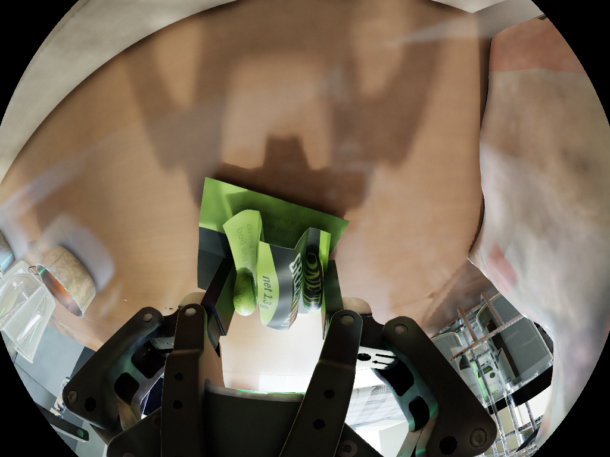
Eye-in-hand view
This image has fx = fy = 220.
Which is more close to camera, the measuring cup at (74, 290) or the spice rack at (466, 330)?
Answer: measuring cup
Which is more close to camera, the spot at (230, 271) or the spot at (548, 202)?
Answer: spot at (548, 202)
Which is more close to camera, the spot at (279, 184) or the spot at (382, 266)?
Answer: spot at (279, 184)
